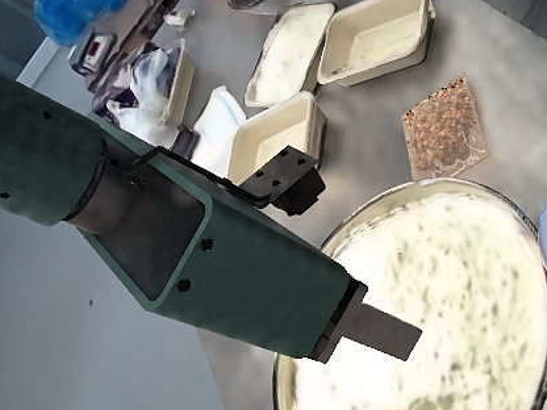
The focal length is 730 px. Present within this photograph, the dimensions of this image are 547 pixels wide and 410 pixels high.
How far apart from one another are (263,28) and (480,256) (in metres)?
0.842

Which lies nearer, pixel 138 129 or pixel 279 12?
pixel 279 12

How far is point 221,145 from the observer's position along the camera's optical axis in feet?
4.215

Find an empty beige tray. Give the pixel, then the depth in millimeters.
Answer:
(380,29), 1073 millimeters

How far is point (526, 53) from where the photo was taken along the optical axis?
850 mm

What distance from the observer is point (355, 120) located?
40.94 inches

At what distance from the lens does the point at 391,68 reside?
3.284 ft

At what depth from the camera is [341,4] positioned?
46.75 inches

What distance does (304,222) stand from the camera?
1034 mm

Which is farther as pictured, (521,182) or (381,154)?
(381,154)

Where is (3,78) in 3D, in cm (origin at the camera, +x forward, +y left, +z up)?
(27.3, 9.8, 4.6)

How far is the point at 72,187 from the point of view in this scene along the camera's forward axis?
0.920 ft

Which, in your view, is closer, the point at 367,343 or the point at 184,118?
the point at 367,343

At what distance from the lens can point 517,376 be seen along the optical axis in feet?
1.815

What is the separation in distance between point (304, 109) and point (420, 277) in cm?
50.6

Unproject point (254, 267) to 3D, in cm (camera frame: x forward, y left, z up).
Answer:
(26.6, 0.7, -2.3)

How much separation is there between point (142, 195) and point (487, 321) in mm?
377

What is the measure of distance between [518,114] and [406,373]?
36.8 cm
